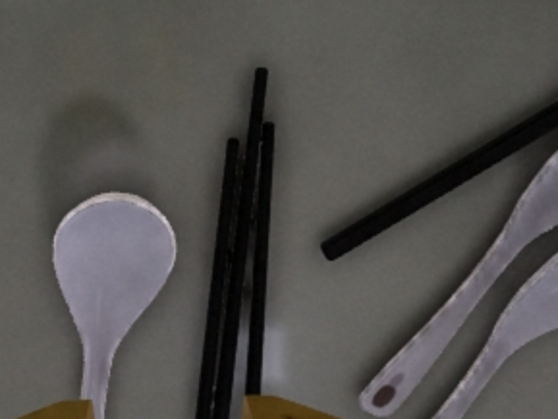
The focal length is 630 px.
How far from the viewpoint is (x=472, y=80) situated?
0.230 meters

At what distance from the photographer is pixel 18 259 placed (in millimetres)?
212

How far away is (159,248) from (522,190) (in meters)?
0.137

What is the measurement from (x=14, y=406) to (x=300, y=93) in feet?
0.532

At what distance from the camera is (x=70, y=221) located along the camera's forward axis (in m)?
0.183

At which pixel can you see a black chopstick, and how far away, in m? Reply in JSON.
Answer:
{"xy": [255, 344], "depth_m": 0.241}

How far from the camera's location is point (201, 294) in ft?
0.771

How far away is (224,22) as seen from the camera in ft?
0.661

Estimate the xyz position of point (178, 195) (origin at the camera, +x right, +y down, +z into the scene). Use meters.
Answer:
(-0.036, -0.005, 0.218)

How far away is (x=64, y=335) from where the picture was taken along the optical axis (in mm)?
227

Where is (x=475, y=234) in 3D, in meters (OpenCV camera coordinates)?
(0.072, 0.010, 0.254)

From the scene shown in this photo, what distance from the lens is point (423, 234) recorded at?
0.248m

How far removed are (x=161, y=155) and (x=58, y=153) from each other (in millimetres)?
34

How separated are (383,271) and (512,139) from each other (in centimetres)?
6.4

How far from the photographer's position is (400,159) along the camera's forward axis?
0.769 ft
